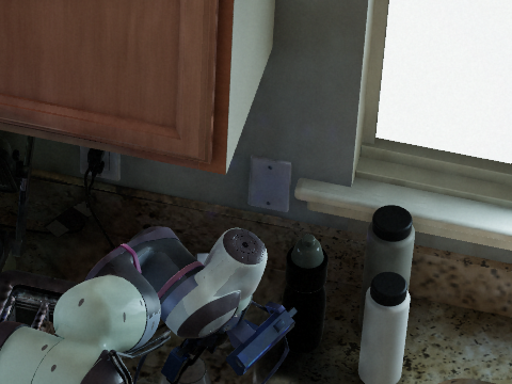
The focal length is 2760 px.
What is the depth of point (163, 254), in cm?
404.6
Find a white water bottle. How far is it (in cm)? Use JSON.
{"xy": [390, 322], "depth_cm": 431.8}
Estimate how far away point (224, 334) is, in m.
4.188
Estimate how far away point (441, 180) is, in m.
4.466
